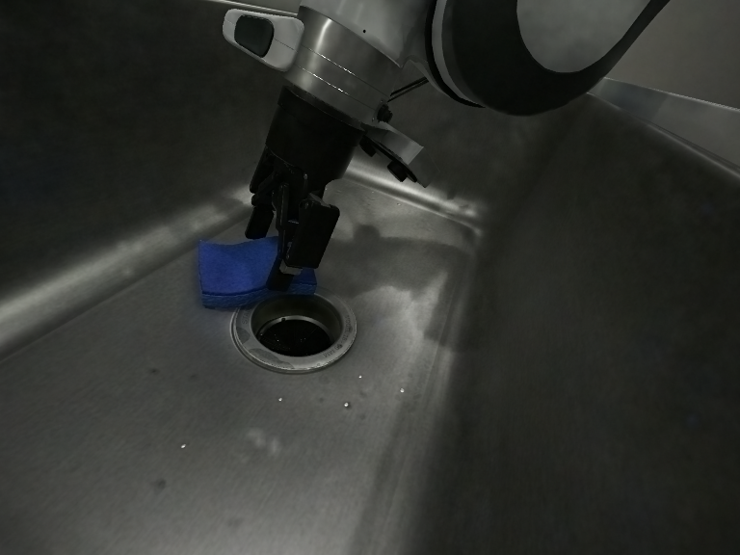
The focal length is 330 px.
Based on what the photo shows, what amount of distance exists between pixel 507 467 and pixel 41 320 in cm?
34.7

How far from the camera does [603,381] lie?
5.69 inches

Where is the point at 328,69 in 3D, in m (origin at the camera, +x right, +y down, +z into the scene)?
(-0.029, -0.145, 0.233)

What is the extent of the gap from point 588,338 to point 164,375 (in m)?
0.287

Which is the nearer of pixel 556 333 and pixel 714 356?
pixel 714 356

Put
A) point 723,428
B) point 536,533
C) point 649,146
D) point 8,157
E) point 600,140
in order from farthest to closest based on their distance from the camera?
point 600,140 > point 8,157 > point 649,146 > point 536,533 > point 723,428

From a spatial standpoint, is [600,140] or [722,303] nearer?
[722,303]

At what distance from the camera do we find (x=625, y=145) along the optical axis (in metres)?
0.234

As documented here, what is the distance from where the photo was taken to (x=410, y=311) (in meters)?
0.369

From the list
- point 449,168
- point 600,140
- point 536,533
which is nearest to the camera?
point 536,533

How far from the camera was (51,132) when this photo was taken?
252mm

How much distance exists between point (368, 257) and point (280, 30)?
0.848ft

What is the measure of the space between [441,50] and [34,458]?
356mm

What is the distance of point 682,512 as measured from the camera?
9.0 cm

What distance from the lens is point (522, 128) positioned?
492mm

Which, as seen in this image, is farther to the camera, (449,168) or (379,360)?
(449,168)

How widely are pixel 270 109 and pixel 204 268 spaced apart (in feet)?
0.919

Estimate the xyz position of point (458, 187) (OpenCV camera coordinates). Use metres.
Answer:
(0.151, -0.154, 0.571)

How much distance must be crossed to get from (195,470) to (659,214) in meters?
0.298

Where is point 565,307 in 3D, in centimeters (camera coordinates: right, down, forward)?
(12.4, 1.9, 21.1)

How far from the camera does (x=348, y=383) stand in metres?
0.287

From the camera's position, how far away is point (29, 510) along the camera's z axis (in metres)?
0.179

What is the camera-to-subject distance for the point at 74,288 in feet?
0.927
